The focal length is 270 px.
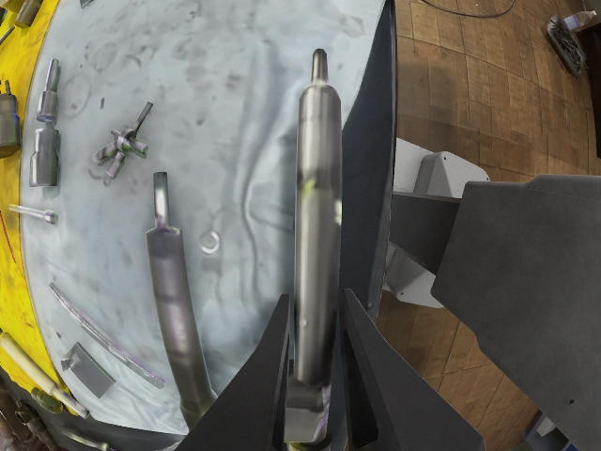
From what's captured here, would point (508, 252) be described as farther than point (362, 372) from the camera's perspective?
Yes

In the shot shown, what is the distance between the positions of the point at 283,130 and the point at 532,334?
0.24 m

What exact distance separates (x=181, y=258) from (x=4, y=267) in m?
0.19

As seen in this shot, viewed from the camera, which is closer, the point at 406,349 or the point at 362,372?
the point at 362,372

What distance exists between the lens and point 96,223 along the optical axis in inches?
4.84

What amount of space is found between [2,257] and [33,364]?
10.2cm

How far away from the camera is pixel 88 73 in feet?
0.36

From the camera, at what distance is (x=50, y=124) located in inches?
4.41

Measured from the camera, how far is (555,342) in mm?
123

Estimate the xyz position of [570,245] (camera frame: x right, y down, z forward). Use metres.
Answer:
(0.209, 0.016, 0.134)

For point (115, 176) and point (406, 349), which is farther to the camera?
point (406, 349)

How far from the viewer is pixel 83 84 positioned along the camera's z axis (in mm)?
109

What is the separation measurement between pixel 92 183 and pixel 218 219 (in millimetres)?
81

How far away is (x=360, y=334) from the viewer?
7.4cm

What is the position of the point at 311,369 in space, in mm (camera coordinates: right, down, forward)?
(4, 59, 100)

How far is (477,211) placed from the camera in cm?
27.1

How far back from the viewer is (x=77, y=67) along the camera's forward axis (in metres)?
0.11
